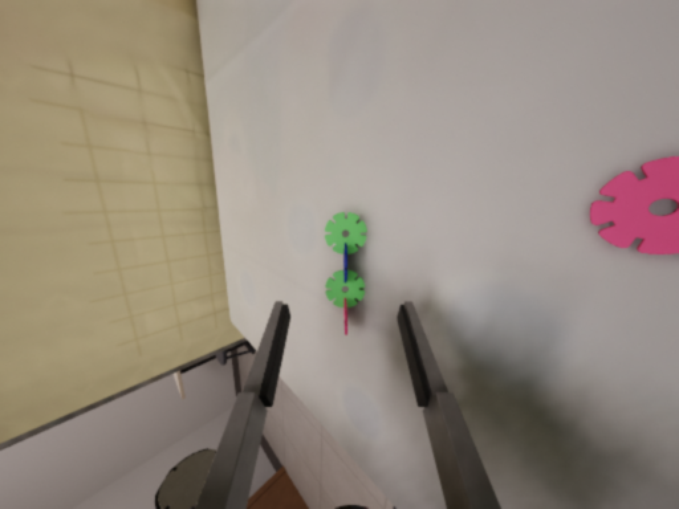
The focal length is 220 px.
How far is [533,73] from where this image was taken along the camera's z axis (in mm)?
92

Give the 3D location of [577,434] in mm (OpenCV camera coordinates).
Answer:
(111, 84, 101)

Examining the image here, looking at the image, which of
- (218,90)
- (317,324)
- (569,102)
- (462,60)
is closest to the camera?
(569,102)

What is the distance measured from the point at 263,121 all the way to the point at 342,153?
0.134 m

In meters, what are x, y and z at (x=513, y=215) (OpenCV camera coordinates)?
(0.084, -0.019, 0.104)

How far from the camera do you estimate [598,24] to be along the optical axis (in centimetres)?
7.8

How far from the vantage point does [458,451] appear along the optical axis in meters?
0.068

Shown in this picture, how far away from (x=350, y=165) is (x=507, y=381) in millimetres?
169

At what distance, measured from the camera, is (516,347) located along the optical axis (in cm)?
11.2

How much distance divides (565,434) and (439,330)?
0.068m

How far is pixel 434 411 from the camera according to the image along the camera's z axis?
0.269 ft

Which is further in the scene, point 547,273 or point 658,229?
point 547,273

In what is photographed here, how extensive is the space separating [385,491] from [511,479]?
0.134 metres

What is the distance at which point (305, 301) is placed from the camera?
0.802ft

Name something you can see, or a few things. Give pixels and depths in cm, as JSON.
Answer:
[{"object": "green snowflake block", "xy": [338, 276], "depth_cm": 17.3}, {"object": "magenta snowflake block", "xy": [659, 175], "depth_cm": 7.3}]

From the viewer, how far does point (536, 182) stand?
0.317ft

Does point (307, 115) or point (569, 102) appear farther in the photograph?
point (307, 115)

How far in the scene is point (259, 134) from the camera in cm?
25.4
